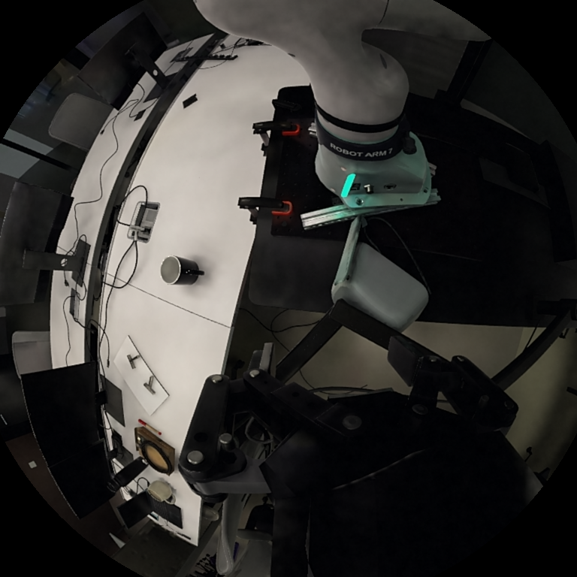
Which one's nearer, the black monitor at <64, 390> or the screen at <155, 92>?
The black monitor.

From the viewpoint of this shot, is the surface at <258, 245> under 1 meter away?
Yes.

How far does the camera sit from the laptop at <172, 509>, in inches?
26.8 inches.

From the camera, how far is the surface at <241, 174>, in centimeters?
63.6 centimeters.

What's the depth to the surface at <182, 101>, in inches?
28.3 inches.

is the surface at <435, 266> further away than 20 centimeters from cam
Yes.

